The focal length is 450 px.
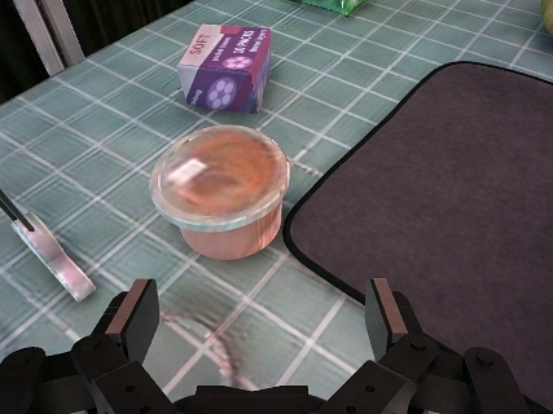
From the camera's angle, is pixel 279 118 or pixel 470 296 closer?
pixel 470 296

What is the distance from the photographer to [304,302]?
27.7 cm

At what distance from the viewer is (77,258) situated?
0.303 meters

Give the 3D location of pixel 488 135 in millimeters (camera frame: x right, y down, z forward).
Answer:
(173, -59, 365)

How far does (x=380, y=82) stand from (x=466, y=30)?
0.143 meters

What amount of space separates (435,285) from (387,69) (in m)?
0.247

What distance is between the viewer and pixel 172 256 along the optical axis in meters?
0.302

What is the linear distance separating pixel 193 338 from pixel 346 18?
40.1cm

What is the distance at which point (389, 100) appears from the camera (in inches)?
16.05

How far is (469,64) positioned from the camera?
43.4 cm

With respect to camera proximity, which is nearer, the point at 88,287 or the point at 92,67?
the point at 88,287

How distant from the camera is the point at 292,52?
1.528 ft

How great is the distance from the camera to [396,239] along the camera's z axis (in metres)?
0.299

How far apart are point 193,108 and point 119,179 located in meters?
0.100

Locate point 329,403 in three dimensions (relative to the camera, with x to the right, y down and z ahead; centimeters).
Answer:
(1.3, 4.9, 11.1)

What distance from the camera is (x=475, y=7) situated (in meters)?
0.519

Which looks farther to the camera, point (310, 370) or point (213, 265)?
point (213, 265)

